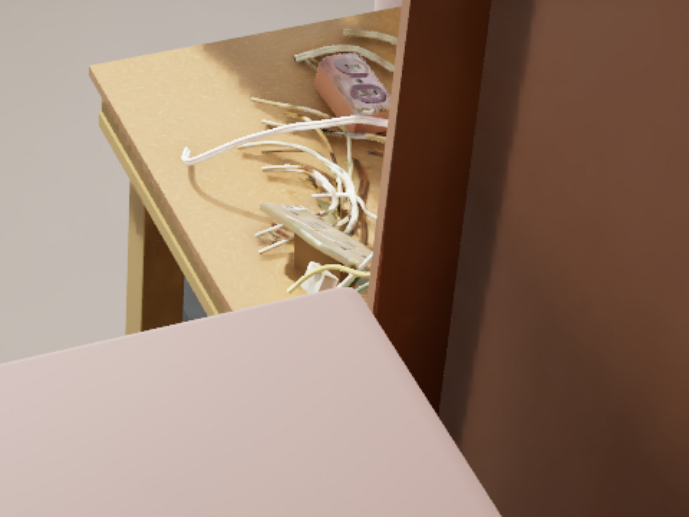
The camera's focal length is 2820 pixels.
Q: Does point (521, 256) sit beyond the 10 ft mark from the camera?
A: nope
Q: From where this photo was taken, how far away is point (503, 295)? Reply in plain English.
A: Its depth is about 6.6 ft.
Q: Range to point (622, 335)? Reply in plain English.
A: Estimated at 6.0 ft.
